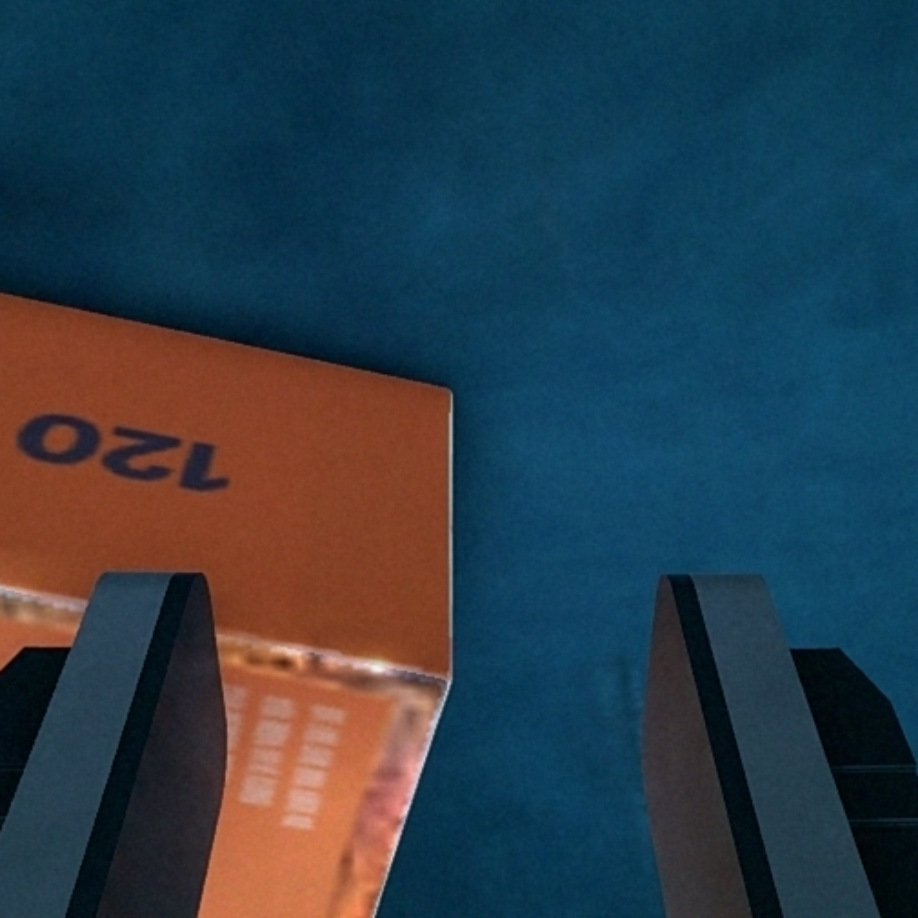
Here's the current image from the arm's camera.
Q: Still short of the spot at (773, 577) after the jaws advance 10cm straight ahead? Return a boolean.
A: false
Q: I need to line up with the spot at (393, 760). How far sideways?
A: left by 0.5cm
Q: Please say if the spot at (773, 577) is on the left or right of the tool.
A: right
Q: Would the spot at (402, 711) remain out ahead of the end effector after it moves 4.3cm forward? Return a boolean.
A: false
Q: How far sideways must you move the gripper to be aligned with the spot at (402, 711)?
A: left by 0.3cm
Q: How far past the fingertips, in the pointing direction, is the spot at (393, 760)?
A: 2.4cm
